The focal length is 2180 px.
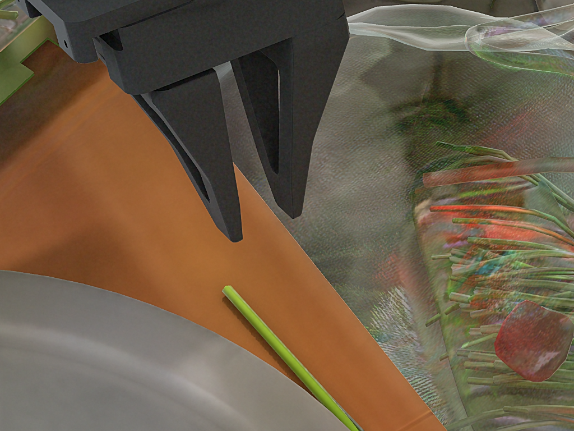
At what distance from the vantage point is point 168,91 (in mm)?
632

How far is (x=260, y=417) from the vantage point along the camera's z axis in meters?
0.648

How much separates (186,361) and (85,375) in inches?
1.34

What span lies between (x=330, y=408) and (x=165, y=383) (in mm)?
111

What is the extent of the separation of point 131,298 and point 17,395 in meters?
0.051

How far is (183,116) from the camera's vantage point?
641 mm

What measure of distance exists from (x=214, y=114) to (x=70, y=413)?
0.111 metres

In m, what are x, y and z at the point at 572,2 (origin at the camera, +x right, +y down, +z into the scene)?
(0.163, -0.122, 1.245)

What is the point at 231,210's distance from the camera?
681 millimetres

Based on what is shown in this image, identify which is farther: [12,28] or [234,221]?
[12,28]

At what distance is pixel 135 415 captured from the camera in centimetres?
67.5

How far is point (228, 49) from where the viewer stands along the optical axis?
636 mm

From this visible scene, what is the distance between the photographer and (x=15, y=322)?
0.668 m

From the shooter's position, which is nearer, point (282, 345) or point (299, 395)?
point (299, 395)

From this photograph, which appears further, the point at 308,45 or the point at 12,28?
the point at 12,28

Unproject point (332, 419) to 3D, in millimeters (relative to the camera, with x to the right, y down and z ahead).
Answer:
(14, 61, 647)

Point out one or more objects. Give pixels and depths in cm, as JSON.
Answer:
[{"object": "single green chive stalk", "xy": [246, 309], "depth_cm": 77.8}]

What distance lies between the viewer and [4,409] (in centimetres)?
69.3
